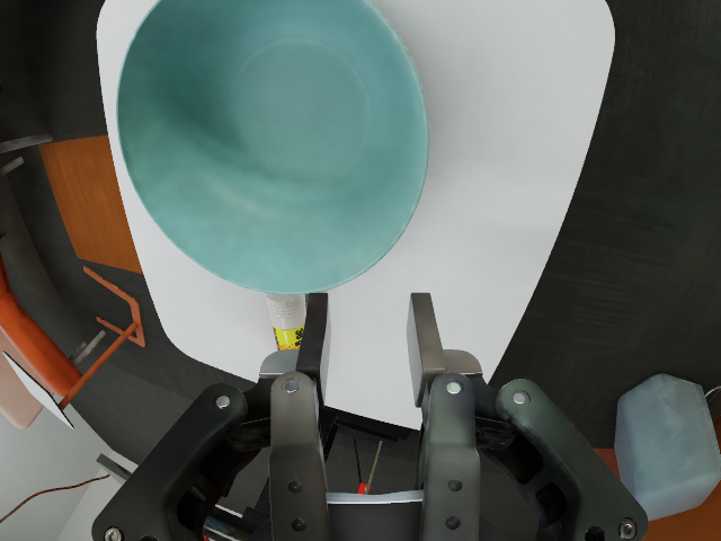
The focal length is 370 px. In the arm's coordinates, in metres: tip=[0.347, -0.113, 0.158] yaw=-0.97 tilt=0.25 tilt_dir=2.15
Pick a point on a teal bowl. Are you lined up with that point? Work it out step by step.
Teal bowl: pixel (261, 126)
Where the gripper would land: (409, 196)
Gap right in the image ≈ -0.094 m
Gap up in the image ≈ 0.041 m
Image right, in the arm's axes = (cos(yaw), sin(yaw)) = (cos(-0.97), sin(-0.97)) = (0.565, -0.825)
Image up, in the arm's axes = (-sin(yaw), cos(yaw)) = (0.825, 0.565)
Move = gap right * image right + gap up * image up = -0.094 * (0.565, -0.825) + 0.041 * (0.825, 0.565) = (-0.019, 0.101) m
New position = tip + move = (0.347, -0.113) + (-0.019, 0.101) = (0.328, -0.012) m
Distance to move = sqrt((-0.019)^2 + 0.101^2) = 0.103 m
Lined up (within 0.02 m)? 0.103 >= 0.02, so no
